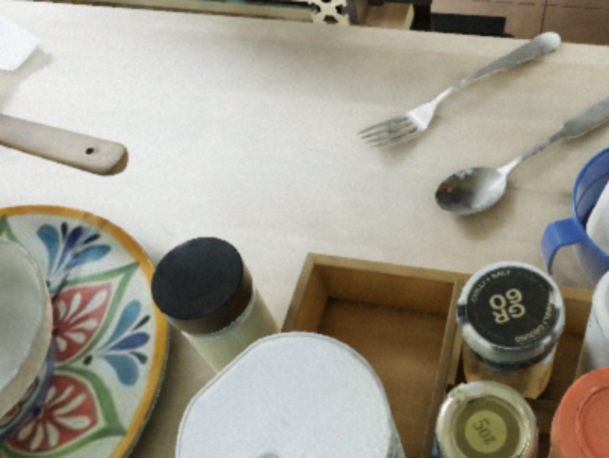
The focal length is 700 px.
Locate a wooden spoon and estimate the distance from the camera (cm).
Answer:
(85, 145), 50.5 cm

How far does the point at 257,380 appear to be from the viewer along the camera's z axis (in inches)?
11.67

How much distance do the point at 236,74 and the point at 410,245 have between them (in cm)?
24.0

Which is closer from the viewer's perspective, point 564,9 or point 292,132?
point 292,132

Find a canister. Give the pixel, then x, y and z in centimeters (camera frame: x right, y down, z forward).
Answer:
(274, 433), at (-1.1, 8.0, 28.3)

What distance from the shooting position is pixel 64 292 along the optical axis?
0.523 meters

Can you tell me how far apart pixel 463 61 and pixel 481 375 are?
304 millimetres

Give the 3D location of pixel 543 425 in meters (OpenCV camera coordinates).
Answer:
(0.133, 0.109, 0.379)

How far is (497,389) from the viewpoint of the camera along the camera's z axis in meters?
0.332

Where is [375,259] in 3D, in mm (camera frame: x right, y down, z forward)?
(51, 21, 489)

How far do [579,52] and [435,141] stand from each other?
15.2 cm

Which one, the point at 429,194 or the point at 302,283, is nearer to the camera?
the point at 302,283

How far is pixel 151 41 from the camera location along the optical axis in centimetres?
67.3

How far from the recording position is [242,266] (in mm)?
376

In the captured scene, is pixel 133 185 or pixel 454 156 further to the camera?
pixel 133 185

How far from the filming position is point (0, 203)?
23.42 inches

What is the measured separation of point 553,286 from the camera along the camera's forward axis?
346 millimetres

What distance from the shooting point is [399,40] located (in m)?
0.608

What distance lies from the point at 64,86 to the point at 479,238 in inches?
15.89
